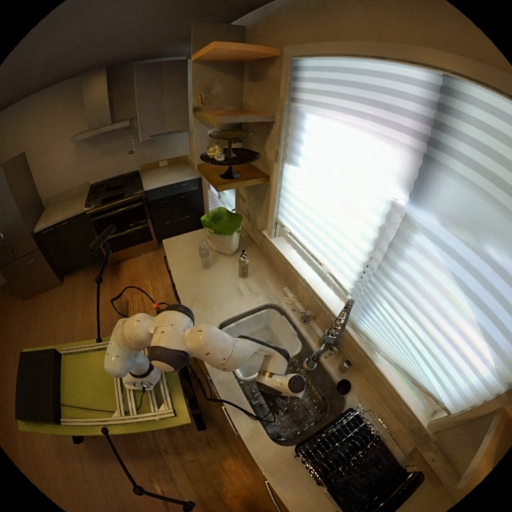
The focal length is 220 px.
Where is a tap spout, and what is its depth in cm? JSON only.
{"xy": [313, 362], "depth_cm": 70.5}
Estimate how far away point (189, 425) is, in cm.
131.7
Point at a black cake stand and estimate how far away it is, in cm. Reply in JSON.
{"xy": [246, 159], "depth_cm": 102.9}
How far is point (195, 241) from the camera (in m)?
1.542
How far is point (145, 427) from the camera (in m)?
0.746
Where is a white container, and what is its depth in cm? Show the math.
Position in the image: (225, 220)
Edges: (200, 220), (239, 237)
Size in pixels = sqrt((239 - 200)^2 + (237 - 220)^2) = 43 px
Physical size: about 27.2 cm
Depth = focal length * physical size / size in pixels = 220 * 27.2 / 43 = 139.2 cm
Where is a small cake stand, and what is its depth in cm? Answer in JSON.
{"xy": [241, 135], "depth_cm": 96.9}
